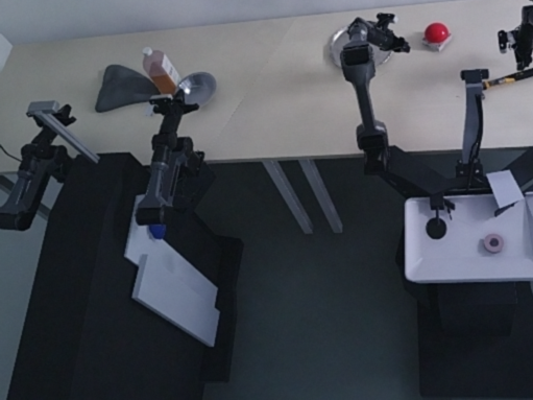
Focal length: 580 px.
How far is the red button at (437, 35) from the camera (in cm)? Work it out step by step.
Actual span ≈ 10.3 cm
Edge pixels: (424, 30), (449, 41)
Span in the image = sqrt((449 - 424)^2 + (41 - 30)^2) = 27 px
Depth = focal length * actual span / span in the image = 580 * 10.3 / 27 = 221.3 cm
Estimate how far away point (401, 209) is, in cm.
272.2
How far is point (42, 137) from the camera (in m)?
2.061
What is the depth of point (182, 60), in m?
2.455
